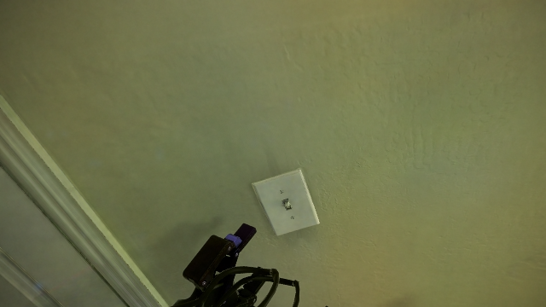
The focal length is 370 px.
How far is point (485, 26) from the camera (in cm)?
48.3
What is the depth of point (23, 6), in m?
0.419
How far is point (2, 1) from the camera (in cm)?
41.5
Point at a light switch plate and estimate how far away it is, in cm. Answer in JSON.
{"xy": [274, 188], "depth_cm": 59.1}
